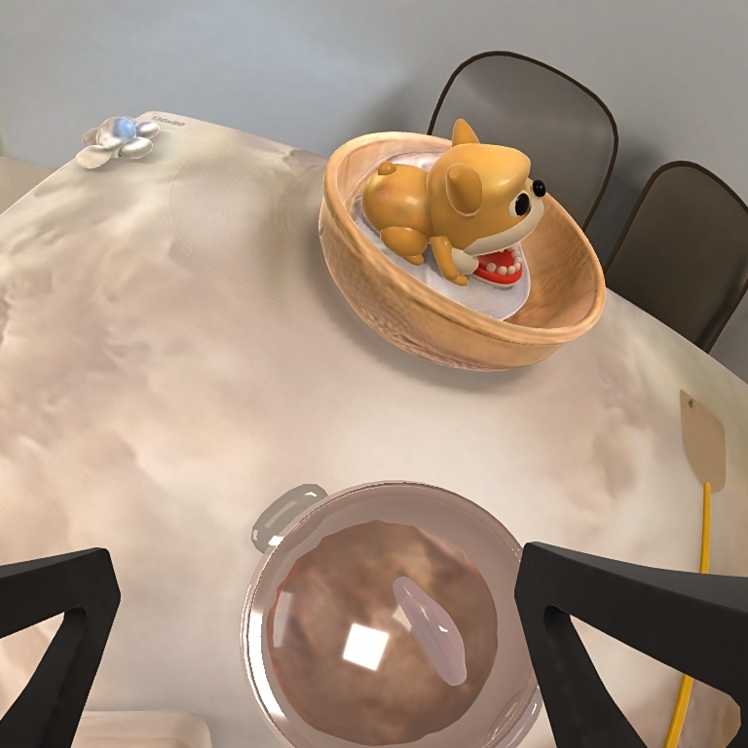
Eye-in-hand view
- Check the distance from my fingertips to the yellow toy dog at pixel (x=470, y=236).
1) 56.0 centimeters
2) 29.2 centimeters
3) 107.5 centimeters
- 2
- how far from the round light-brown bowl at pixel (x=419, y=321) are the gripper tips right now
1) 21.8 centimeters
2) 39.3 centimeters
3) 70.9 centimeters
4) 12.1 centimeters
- 1
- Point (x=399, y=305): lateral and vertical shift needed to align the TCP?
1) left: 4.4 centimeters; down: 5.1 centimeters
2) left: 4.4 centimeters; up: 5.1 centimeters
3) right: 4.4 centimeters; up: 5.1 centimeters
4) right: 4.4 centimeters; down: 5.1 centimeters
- 3
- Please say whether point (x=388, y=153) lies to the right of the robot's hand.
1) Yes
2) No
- 1
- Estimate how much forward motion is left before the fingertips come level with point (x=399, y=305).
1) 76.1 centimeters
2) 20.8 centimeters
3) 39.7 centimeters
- 2
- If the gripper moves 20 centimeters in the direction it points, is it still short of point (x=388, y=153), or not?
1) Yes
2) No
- 1
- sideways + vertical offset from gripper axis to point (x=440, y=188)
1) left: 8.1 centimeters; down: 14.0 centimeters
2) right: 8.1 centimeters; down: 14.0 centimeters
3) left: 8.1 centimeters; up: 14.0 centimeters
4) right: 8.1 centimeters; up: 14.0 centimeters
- 4
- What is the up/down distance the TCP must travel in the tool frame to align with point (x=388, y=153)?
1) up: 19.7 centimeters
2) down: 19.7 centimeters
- 1
